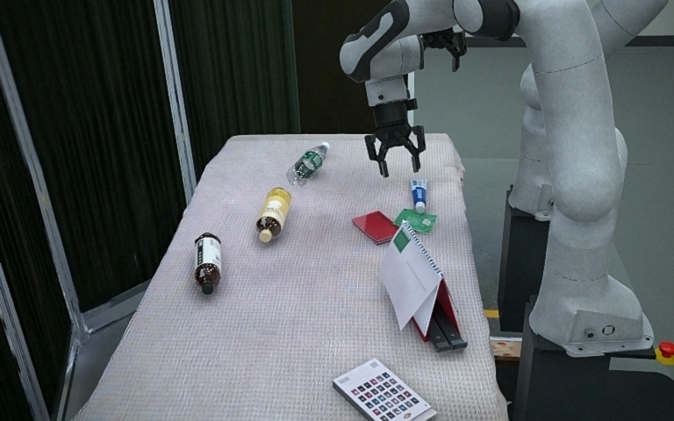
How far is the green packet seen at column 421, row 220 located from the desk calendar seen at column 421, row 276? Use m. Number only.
0.42
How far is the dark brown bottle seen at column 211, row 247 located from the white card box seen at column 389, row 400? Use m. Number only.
0.58
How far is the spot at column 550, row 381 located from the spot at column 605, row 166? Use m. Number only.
0.47
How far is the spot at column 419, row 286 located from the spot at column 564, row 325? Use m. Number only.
0.27
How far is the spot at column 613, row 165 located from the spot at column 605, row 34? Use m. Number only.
0.50
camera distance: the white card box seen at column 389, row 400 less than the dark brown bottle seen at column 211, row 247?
yes
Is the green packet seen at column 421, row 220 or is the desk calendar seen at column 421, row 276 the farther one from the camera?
green packet
